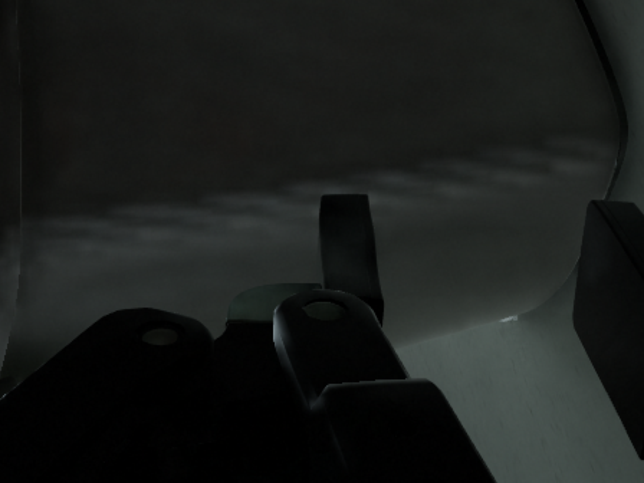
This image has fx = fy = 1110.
The distance from the gripper fingertips to the spot at pixel 53,214 is what, in mm? Just the number. 145
